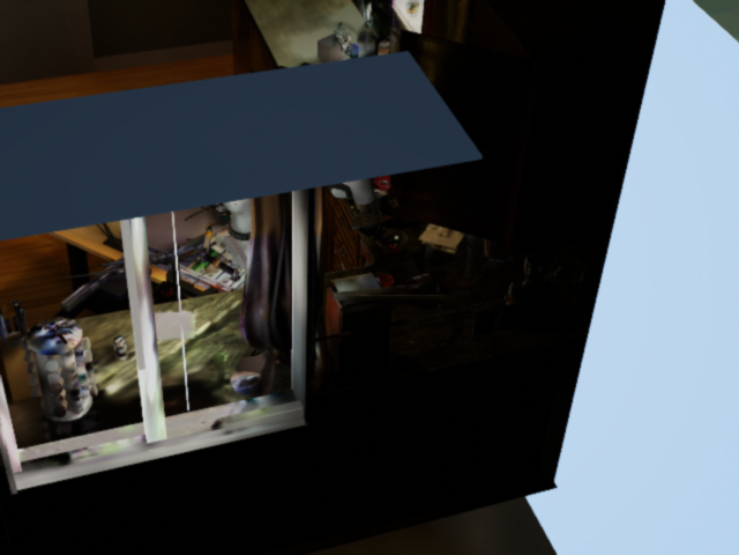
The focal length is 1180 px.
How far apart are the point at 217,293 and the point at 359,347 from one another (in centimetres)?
84.4

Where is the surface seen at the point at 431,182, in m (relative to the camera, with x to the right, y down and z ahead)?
(0.216, -0.334, 4.145)

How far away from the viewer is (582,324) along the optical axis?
460.6 centimetres

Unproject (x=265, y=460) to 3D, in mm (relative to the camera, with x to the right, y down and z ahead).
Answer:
(-397, 696, 4498)

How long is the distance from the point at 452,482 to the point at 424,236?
3.425 ft

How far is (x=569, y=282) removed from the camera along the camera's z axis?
4.645 meters

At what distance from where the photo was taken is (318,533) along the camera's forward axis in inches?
193.24

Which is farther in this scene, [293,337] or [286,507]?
[286,507]

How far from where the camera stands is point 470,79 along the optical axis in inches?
150.83

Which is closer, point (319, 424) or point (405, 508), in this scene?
point (319, 424)

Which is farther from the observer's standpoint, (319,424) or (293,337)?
(319,424)

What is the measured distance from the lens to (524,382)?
4697 mm

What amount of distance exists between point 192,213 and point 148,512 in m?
1.359

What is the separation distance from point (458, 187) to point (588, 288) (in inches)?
29.06

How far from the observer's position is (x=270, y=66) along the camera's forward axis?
6189 mm

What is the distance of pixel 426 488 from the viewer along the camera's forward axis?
16.235 ft

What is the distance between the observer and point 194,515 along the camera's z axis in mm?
4572
